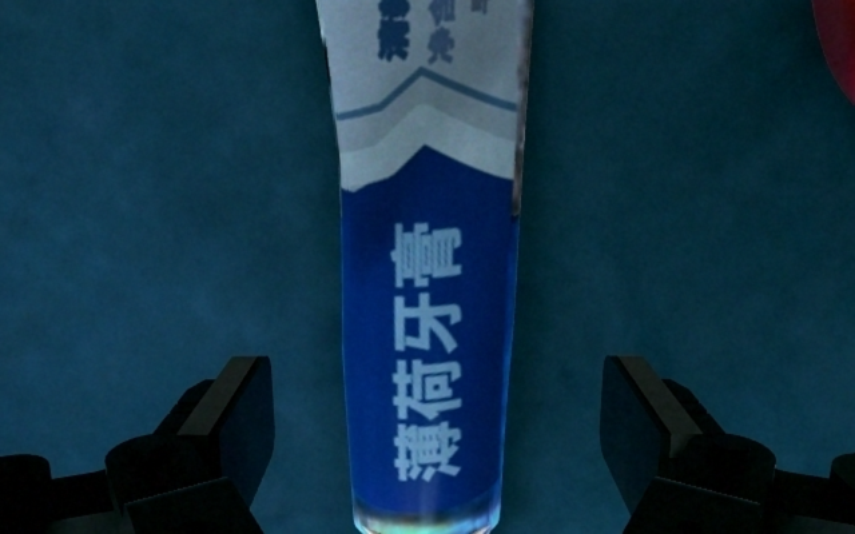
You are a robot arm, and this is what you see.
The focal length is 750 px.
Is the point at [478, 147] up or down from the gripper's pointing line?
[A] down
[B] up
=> [B]
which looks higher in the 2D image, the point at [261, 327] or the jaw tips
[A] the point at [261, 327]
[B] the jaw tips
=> [A]
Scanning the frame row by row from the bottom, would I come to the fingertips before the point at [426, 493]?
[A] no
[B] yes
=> [A]
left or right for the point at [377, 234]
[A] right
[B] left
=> [B]
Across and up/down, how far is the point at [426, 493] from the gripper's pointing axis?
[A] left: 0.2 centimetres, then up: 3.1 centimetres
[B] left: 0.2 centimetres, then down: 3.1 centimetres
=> [B]
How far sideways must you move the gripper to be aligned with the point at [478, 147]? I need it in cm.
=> right: 1.0 centimetres
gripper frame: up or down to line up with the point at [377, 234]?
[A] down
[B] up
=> [B]
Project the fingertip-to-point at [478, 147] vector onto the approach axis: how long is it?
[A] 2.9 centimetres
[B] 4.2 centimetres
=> [A]
